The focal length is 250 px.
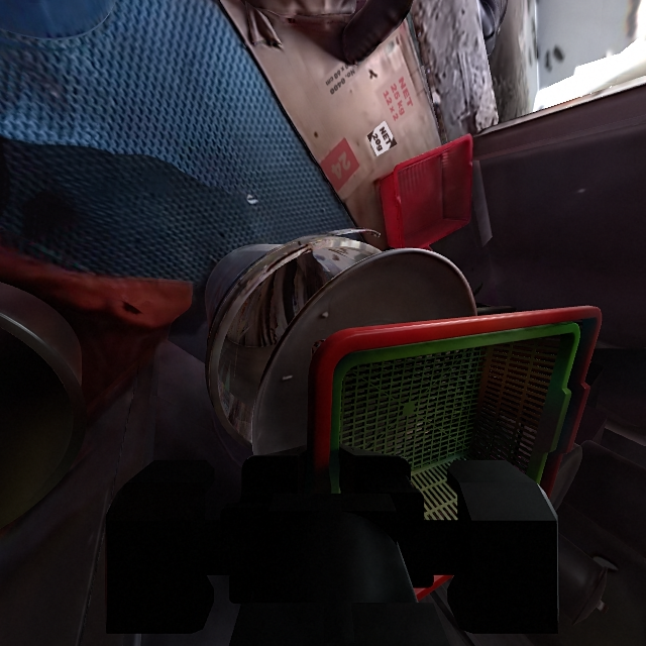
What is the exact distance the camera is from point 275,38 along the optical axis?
1.487 feet

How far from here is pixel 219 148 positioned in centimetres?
47.9

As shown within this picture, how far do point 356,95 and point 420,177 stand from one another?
0.916 ft

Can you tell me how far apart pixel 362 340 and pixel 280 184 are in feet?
1.757

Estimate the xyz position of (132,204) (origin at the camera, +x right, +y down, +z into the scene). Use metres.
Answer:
(-0.336, -0.209, 0.442)

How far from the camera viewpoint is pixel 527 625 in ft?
0.320

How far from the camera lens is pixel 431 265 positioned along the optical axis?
32.4cm

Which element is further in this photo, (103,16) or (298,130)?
(298,130)

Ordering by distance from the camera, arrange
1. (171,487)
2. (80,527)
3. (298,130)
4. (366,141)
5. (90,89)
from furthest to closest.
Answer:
(366,141) > (298,130) > (90,89) > (80,527) > (171,487)

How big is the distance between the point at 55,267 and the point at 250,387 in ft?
1.234

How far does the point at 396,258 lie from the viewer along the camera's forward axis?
0.291 meters

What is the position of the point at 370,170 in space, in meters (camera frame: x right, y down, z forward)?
(0.124, -0.396, 0.648)

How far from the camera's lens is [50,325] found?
0.352 metres

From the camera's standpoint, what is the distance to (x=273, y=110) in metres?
0.504

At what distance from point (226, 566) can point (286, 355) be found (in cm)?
19.8

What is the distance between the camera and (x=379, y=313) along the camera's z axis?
34.6cm

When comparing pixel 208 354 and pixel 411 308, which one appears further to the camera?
pixel 411 308
